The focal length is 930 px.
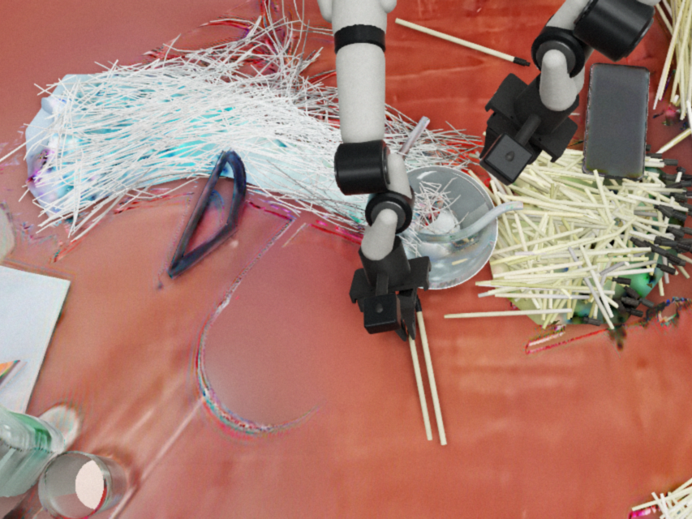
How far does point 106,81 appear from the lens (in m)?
1.36

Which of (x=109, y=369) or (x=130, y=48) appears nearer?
(x=109, y=369)

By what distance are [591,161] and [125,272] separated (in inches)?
26.49

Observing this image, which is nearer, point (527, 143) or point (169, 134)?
point (527, 143)

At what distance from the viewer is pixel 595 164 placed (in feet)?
4.16

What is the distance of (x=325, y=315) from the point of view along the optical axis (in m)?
1.29

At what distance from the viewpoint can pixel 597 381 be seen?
1.24 m

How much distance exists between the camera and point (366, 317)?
1117mm

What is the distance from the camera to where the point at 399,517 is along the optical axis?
122.7cm

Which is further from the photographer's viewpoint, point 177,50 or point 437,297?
point 177,50

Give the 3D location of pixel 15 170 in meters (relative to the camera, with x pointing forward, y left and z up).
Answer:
(1.382, 0.496, 0.133)

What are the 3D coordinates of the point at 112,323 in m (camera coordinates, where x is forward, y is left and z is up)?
(1.319, 0.334, -0.092)

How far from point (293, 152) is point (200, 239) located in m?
0.18

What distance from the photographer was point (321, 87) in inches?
52.88

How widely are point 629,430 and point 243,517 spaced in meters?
0.52

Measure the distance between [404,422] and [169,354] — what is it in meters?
0.34

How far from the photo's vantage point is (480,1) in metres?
1.36

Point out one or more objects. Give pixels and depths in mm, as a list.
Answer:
- clear glass (70, 493): 1250 mm
- long thin cream rod (500, 55): 1332 mm
